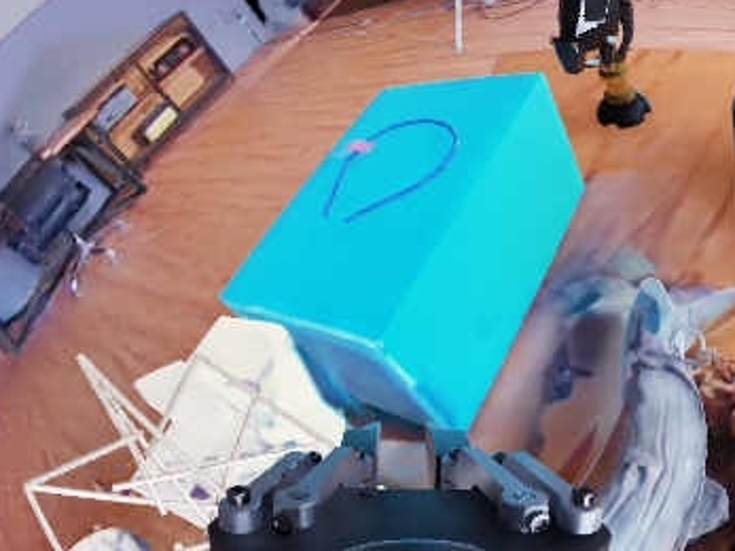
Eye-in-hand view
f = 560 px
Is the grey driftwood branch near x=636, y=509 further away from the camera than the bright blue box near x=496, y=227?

No

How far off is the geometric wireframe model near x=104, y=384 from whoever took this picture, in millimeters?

313

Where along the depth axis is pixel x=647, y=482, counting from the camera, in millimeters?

297

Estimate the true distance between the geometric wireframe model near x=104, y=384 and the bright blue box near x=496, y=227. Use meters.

0.340

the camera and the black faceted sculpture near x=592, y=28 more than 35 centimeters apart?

Yes

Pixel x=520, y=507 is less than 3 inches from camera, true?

No

